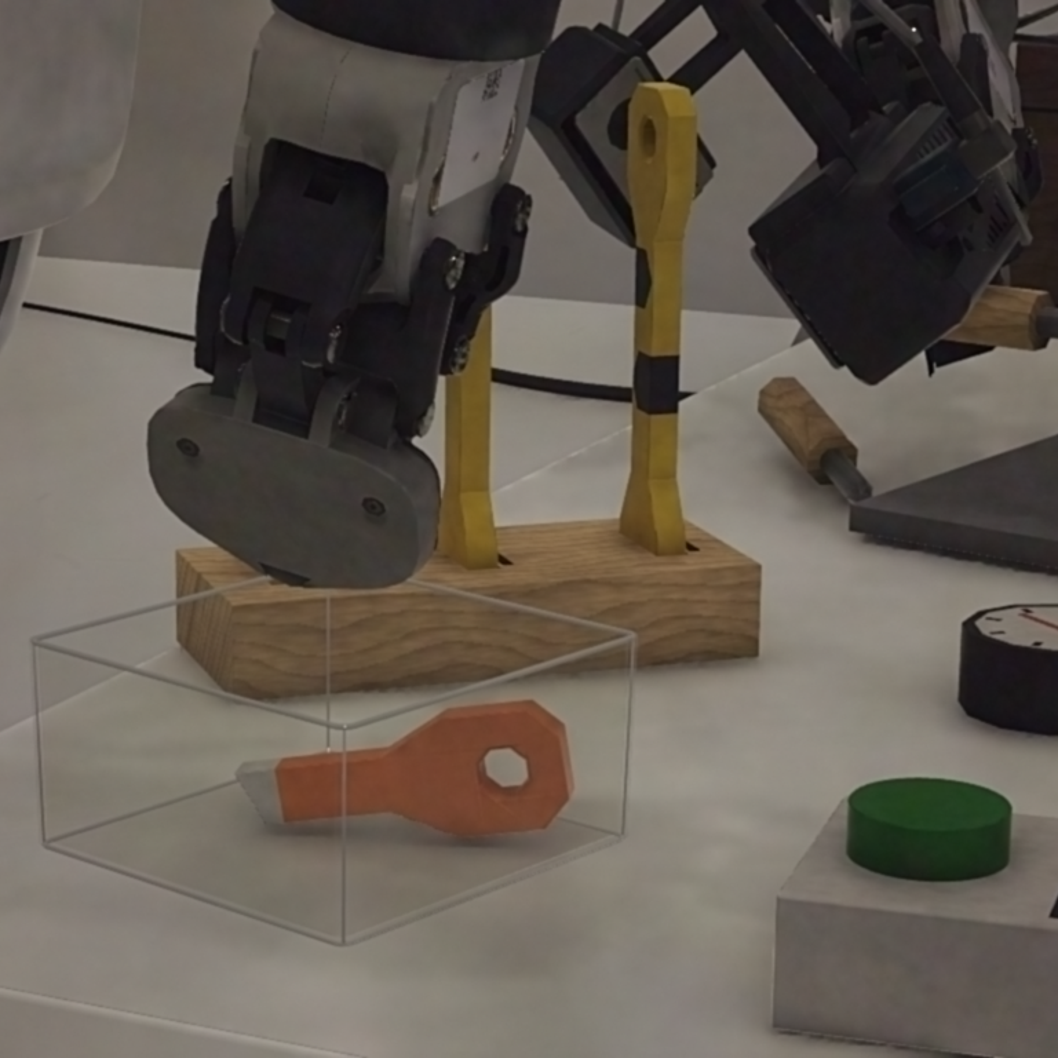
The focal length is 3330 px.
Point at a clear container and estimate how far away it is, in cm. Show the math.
Position in the image: (306, 823)
Endpoints: (34, 753), (630, 770)
Apparent size = √((630 − 34)² + (770 − 753)²) = 596 px
Real size ≈ 12.2 cm
Depth = focal length × real size / apparent size = 3330 × 12.2 / 596 = 68.2 cm
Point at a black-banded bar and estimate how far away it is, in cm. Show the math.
Position in the image: (656, 441)
Endpoints: (652, 554), (663, 82)
Apparent size = √((663 − 652)² + (554 − 82)²) = 472 px
Real size ≈ 11.8 cm
Depth = focal length × real size / apparent size = 3330 × 11.8 / 472 = 83.2 cm
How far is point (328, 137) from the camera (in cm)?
61.9
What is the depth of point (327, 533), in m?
0.67
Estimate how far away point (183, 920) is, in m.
0.65
